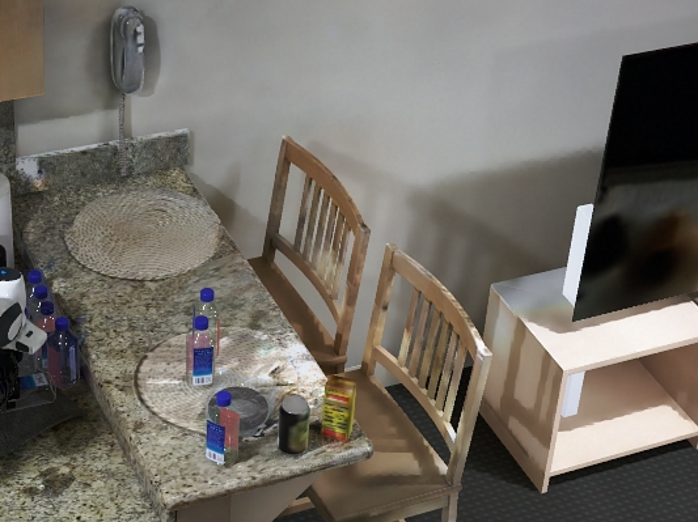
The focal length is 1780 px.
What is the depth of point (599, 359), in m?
5.022
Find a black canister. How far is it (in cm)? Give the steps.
Location: (291, 429)
Edges: (291, 455), (295, 395)
Span in pixels = √((295 - 291)² + (455 - 395)²) = 60 px
Actual span ≈ 13.0 cm
Distance from the camera = focal length × actual span / span in pixels = 1780 × 13.0 / 60 = 385.7 cm
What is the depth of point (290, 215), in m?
4.997
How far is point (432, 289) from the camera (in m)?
4.237
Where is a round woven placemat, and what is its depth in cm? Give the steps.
Location: (139, 232)
Edges: (73, 230), (222, 230)
Span in pixels = 222 - 73 = 149 px
Actual span ≈ 36.8 cm
Distance from the camera = focal length × actual span / span in pixels = 1780 × 36.8 / 149 = 439.6 cm
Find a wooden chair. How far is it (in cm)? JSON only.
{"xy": [401, 454], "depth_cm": 430.1}
